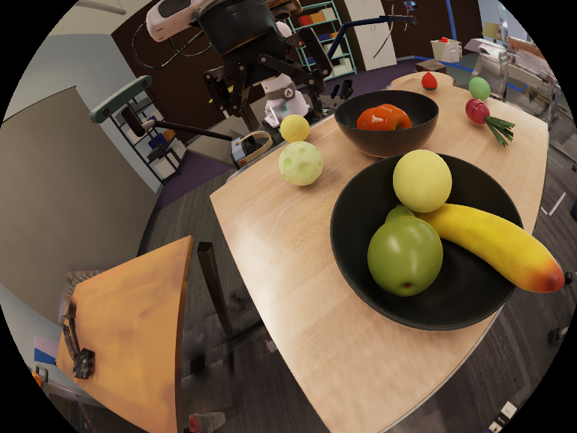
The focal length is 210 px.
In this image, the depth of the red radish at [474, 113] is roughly 9.2 inches.
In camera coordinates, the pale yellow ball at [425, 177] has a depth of 5.6 inches.
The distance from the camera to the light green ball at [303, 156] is 10.4 inches.
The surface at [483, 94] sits 10.7 inches from the camera.
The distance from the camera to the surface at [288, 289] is 8.3 inches.
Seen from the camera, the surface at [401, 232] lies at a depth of 5.2 inches.
